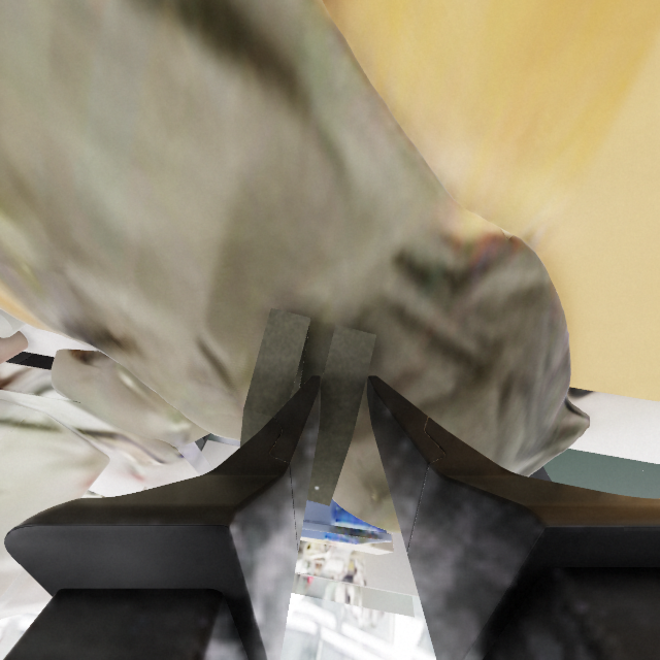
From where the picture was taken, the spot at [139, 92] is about 3 inches away.
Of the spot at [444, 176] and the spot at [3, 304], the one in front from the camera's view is the spot at [444, 176].
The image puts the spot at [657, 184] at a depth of 4 inches.
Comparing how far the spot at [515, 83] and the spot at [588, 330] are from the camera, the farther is the spot at [588, 330].
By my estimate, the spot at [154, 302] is 5 inches from the camera.
